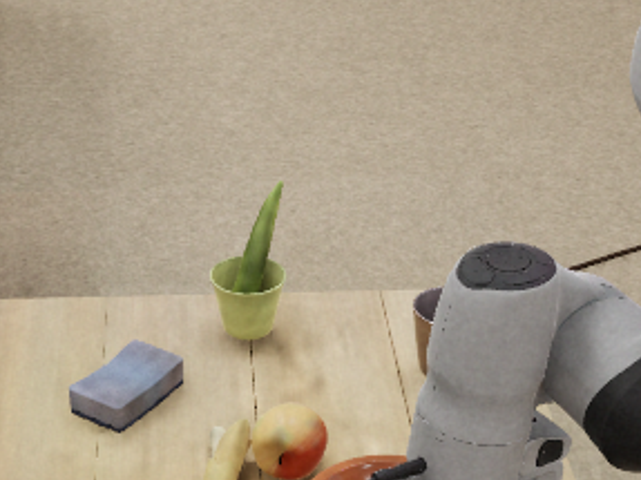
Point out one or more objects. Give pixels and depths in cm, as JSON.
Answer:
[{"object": "blue-grey sponge", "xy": [117, 380], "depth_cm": 151.6}, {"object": "long green vegetable", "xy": [264, 233], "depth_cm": 163.2}, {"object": "green cup", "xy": [253, 324], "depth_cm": 161.9}]

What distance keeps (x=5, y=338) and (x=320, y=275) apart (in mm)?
1053

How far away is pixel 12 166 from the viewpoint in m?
2.949

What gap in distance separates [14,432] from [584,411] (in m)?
0.638

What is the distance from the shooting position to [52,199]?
9.312 feet

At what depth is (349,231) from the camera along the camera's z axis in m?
2.767

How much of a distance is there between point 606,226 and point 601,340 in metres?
1.755

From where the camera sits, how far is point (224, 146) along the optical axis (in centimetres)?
304.9

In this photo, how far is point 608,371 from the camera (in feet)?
3.496

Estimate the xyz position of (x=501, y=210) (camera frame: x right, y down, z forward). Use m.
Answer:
(0.338, -0.054, 2.848)

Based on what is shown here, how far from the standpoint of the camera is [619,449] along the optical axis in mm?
1060

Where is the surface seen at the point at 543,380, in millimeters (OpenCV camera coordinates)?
(167, 105, 1133)

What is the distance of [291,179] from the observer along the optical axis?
9.623 ft

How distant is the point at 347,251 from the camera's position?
106.48 inches

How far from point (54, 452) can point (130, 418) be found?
8.2 cm
